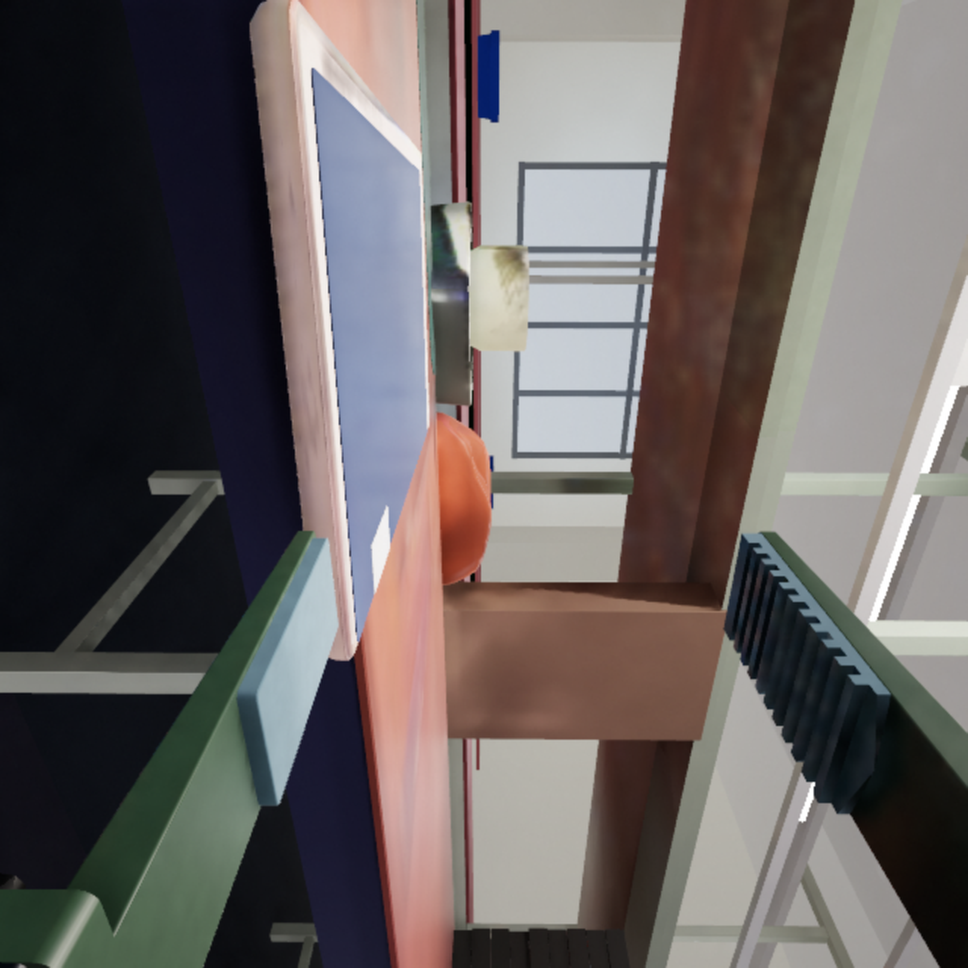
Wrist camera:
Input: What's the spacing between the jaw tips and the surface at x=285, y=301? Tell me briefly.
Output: The surface at x=285, y=301 lies roughly 99 mm from the fingertips.
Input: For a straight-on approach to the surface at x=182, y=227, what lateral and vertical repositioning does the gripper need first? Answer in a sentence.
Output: Pointing the fingers straight at the surface at x=182, y=227 calls for a shift of 116 mm to the left and 64 mm up.
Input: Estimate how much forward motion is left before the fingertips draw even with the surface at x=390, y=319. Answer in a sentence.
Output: In the pointing direction, the distance still to close between the jaws and the surface at x=390, y=319 is 179 mm.
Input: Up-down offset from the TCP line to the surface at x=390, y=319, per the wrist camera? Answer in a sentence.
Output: For the arm to point straight at the surface at x=390, y=319, its up/down shift in the gripper's own frame is 22 mm up.
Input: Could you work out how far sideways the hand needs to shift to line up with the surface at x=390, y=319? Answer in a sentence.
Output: The left/right displacement of the surface at x=390, y=319 relative to the tool tip is 53 mm to the left.
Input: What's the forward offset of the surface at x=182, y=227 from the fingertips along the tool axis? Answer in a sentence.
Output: Moving straight along its axis, the tool tip reaches the level of the surface at x=182, y=227 after 126 mm.
